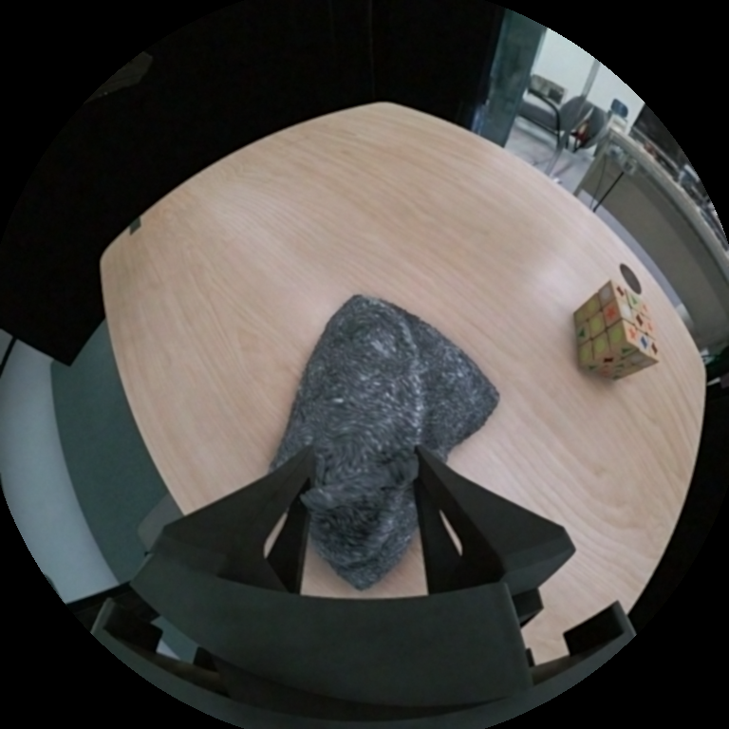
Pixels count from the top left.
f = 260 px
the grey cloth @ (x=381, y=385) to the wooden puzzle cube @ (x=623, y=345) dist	7 inches.
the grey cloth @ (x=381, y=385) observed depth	5 inches.
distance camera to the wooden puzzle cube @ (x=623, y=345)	5 inches.
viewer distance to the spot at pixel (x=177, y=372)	7 inches.
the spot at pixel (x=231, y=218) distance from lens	9 inches.
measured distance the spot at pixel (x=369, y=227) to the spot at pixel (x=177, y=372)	8 inches.
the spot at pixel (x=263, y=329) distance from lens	7 inches.
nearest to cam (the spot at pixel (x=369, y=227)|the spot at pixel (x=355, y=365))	The spot at pixel (x=355, y=365).
